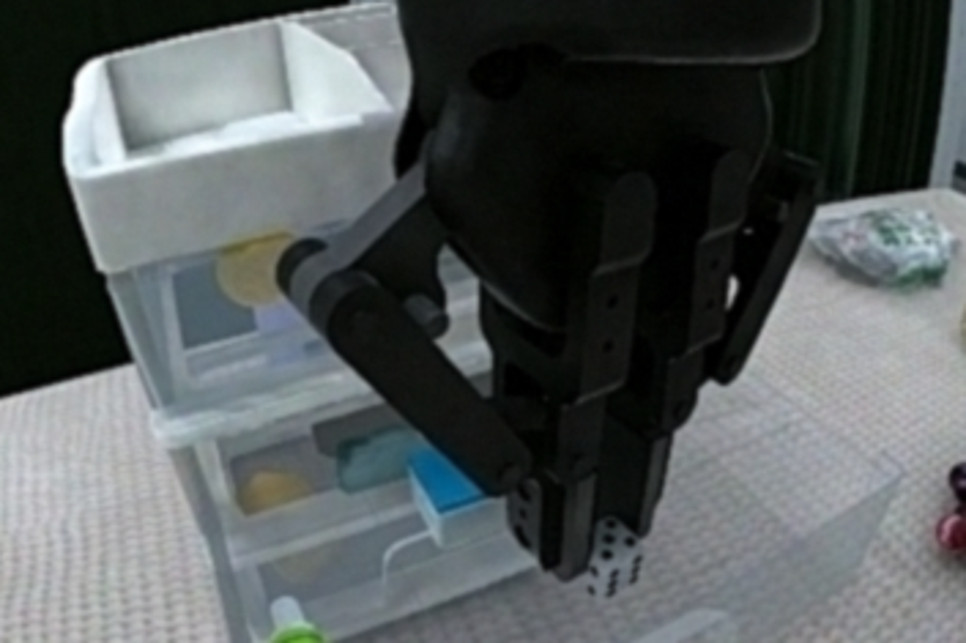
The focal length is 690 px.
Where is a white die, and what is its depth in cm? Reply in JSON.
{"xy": [614, 554], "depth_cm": 16.4}
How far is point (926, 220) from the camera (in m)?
0.519
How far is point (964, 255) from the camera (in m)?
0.558
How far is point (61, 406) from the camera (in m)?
0.476
